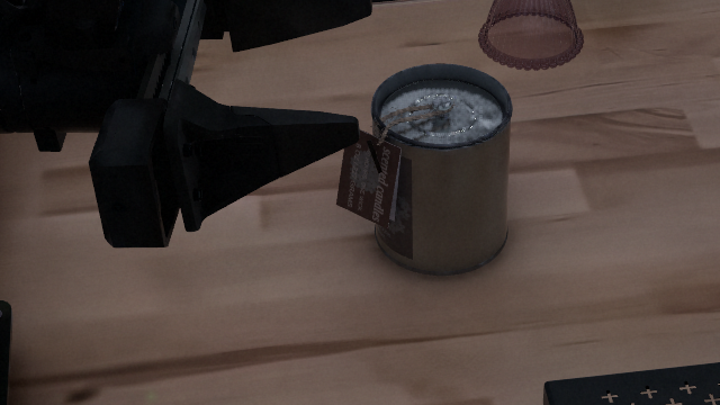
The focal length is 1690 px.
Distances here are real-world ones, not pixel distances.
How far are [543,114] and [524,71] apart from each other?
47mm

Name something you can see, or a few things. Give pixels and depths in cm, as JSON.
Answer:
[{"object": "pink glass candlestick holder", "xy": [531, 35], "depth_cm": 108.4}, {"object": "metal can", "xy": [449, 199], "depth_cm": 91.0}]

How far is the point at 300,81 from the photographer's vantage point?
3.587 feet

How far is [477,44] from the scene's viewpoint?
1.120 metres

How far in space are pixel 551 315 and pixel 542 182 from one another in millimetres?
115

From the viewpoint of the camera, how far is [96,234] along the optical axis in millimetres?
981

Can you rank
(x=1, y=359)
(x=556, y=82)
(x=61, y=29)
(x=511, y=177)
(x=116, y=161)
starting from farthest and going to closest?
(x=556, y=82) → (x=511, y=177) → (x=1, y=359) → (x=61, y=29) → (x=116, y=161)

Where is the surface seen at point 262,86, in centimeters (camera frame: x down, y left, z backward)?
(-7.5, 6.3, -109.1)

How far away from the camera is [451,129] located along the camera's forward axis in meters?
0.910

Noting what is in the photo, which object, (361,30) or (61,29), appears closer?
(61,29)

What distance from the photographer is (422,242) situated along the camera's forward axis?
36.67 inches

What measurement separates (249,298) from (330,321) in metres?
0.049

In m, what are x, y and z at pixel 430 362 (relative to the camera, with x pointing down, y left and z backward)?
(0.084, -0.037, -0.893)

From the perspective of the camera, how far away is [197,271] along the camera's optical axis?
954 millimetres

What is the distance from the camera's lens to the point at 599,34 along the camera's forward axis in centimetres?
112.6

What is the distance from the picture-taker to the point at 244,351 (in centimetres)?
90.3

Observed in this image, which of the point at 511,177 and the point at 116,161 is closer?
the point at 116,161

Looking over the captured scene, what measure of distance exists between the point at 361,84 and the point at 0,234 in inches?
9.95
